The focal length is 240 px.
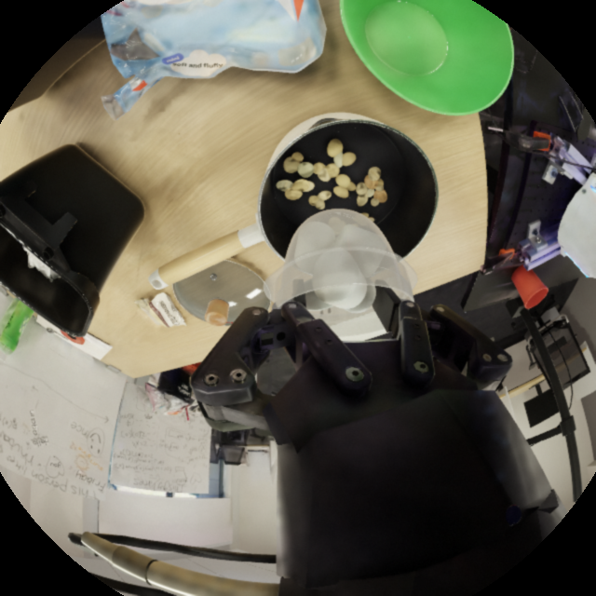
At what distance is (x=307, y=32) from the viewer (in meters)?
0.092

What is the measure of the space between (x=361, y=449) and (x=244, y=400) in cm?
4.9

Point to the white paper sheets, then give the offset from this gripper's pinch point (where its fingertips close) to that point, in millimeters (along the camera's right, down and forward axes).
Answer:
(97,350), offset (-692, 180, 404)

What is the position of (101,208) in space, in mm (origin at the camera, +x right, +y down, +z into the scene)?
(-205, -94, 175)

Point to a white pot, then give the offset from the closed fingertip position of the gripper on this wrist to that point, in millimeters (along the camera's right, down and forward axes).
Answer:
(398, 166), offset (84, -143, 52)

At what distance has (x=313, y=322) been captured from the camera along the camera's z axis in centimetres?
10.1

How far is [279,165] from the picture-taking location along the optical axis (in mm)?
227

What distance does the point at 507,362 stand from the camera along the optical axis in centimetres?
7.4

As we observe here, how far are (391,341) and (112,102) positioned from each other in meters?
0.279

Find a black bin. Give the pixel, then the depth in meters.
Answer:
(74, 240), 0.141 meters

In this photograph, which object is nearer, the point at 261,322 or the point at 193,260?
the point at 261,322

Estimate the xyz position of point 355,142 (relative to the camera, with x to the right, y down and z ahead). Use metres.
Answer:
(0.060, -0.163, 0.207)

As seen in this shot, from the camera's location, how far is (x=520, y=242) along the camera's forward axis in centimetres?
30.8

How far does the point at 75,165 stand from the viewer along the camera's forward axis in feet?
0.496

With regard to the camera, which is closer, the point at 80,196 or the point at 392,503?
the point at 392,503

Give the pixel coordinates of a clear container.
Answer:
(322, 251)

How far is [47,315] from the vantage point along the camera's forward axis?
16.7 cm

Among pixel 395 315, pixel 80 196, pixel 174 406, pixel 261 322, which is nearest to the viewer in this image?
pixel 261 322

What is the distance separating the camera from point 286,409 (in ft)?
0.225

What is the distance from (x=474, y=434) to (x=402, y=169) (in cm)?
27.4

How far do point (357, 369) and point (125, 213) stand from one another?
27.4cm
